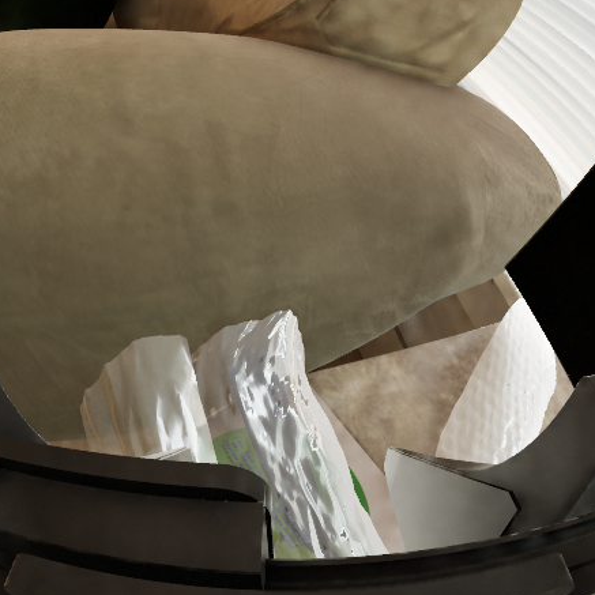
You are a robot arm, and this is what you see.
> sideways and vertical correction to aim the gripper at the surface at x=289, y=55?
Right: 0in and up: 6in.
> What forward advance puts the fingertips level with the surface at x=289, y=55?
~7in.
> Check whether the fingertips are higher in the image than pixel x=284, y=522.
Yes.
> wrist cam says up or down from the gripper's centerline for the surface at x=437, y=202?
Up.
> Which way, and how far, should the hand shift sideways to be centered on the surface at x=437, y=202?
Right: 4in.
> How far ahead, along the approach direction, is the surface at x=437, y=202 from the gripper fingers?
~5in.
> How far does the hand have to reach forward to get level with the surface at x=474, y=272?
~6in.
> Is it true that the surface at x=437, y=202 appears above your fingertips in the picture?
Yes.
